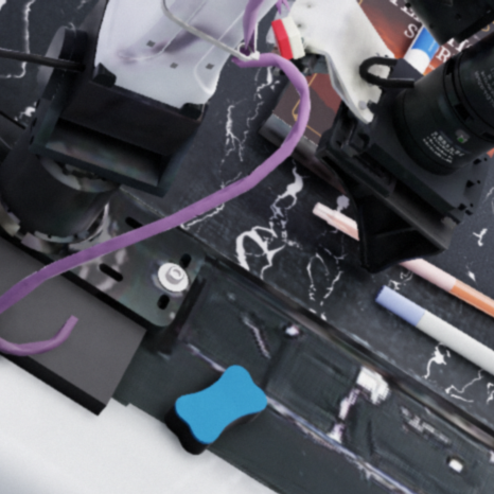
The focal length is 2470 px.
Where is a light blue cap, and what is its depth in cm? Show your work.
Position in the image: (401, 307)
Endpoints: (377, 292), (420, 318)
Apparent size = sqrt((420 - 377)**2 + (318 - 292)**2) = 50 px
True size ~ 3.1 cm
Depth = focal length * true size / apparent size = 2470 * 3.1 / 50 = 153.1 cm
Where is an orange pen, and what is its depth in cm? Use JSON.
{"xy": [488, 306], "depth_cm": 156.8}
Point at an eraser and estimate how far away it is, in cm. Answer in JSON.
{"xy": [199, 418], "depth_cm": 140.6}
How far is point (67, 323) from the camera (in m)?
1.399
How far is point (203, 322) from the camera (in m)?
1.467
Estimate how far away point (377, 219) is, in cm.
150.0
